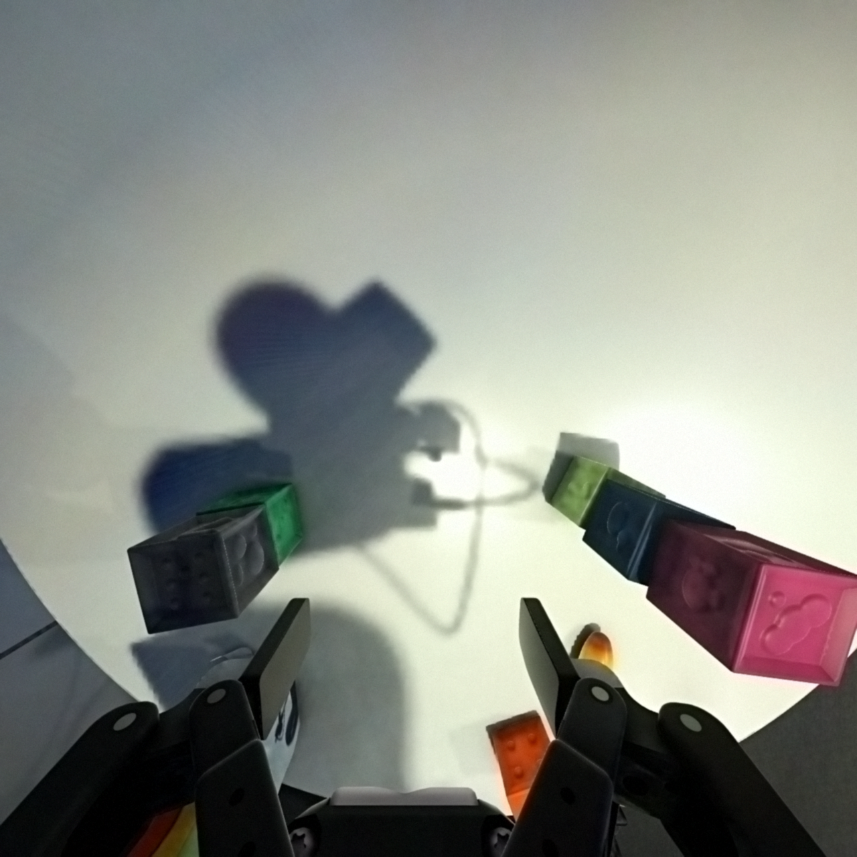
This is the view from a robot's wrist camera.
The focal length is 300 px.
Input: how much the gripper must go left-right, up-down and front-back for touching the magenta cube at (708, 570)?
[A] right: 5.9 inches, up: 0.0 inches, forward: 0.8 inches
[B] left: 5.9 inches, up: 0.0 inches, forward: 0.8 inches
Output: [A]
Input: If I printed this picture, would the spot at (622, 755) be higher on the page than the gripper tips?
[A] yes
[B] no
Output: [B]
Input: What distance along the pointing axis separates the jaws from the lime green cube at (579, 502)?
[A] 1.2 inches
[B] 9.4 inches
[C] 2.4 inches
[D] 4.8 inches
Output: [D]
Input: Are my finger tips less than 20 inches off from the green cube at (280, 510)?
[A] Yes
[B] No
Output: [A]
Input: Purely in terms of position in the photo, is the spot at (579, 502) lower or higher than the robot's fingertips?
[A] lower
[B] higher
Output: [B]
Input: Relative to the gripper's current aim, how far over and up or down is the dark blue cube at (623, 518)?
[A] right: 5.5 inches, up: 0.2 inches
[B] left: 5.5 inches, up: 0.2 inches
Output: [A]
